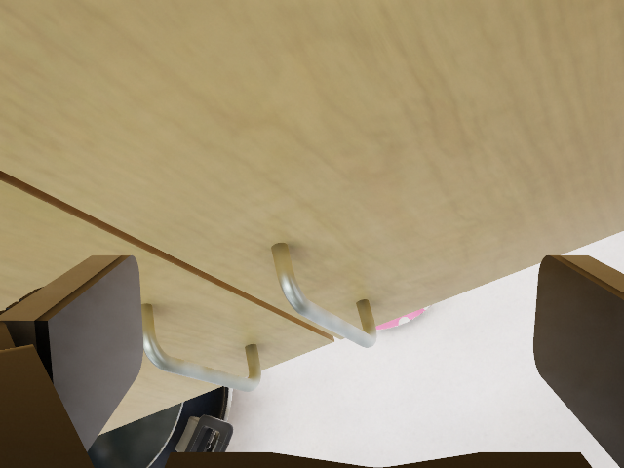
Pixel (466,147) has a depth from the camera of 0.250 m.
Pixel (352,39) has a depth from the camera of 0.186 m.
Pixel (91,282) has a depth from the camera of 0.089 m.
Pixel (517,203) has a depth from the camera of 0.303 m.
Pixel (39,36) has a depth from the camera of 0.160 m.
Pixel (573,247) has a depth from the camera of 0.368 m.
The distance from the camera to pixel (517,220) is 0.320 m.
